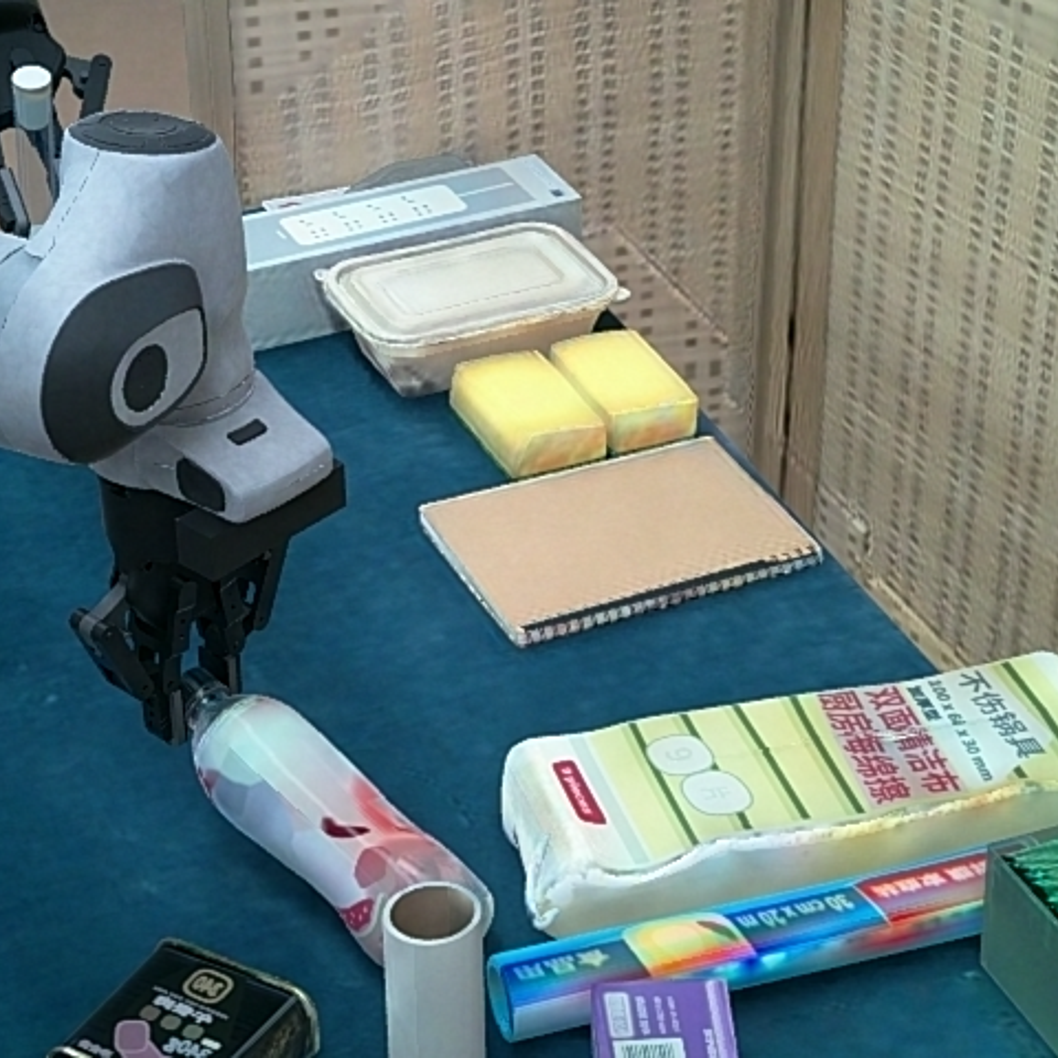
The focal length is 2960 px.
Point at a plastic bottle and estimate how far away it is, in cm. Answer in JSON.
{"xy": [261, 774], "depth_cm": 150.8}
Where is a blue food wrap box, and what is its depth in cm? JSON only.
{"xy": [849, 926], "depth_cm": 149.4}
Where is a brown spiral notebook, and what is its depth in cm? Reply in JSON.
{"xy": [693, 516], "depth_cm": 185.4}
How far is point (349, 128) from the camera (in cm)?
227.3
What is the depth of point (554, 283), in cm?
201.3
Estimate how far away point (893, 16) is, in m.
2.226
